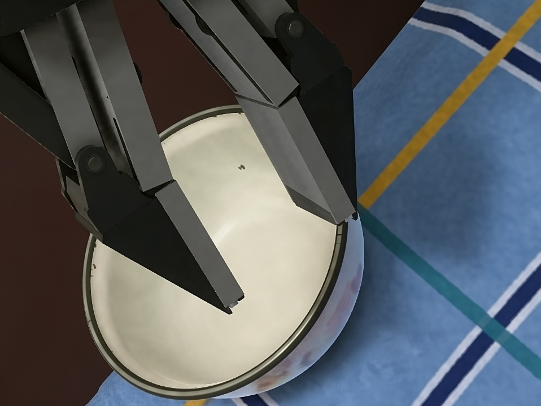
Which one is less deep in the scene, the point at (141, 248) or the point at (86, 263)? the point at (141, 248)
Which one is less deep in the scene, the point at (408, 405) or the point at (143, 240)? the point at (143, 240)
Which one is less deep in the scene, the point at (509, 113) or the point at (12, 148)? the point at (509, 113)
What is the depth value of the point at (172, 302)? 0.402 meters
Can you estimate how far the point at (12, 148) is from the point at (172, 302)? 0.316 meters
